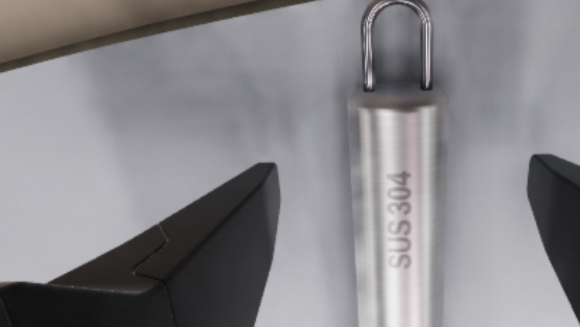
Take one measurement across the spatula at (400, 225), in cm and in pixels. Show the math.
True span ≈ 2.1 cm
Edges: (353, 225), (445, 225)
Span in pixels = 445 - 353 = 92 px
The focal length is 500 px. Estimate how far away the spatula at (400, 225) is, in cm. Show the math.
Depth = focal length * true span / span in pixels = 500 * 2.1 / 92 = 11.4 cm
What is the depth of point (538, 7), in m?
0.108
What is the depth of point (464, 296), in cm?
14.1
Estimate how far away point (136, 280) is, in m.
0.061
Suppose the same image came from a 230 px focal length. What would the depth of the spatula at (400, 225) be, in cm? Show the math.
Depth = focal length * true span / span in pixels = 230 * 2.1 / 92 = 5.2 cm
